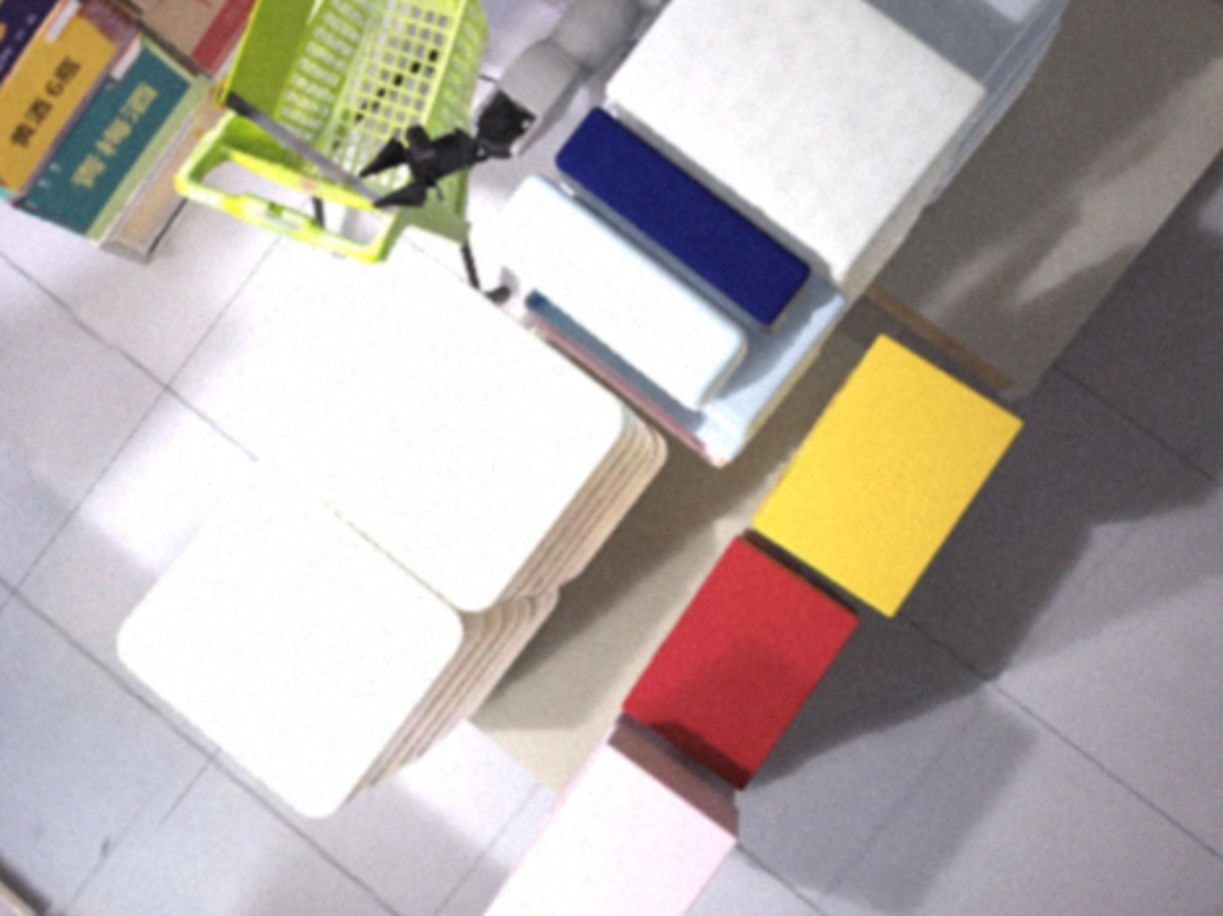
How long do you think the pale blue tissue pack at (657, 316) is? Round it.
0.4 m.
How much distance separates the camera from the pale blue tissue pack at (657, 316)? Round it.
1.5 m.
Confirm or deny: the pale blue tissue pack at (657, 316) is wider than 0.2 m. (Y/N)
N.
Report the depth value at the paper roll pack at (446, 368). Round it.
1.6 m.
I'd like to know the width of the paper roll pack at (446, 368). Round it.
0.4 m.
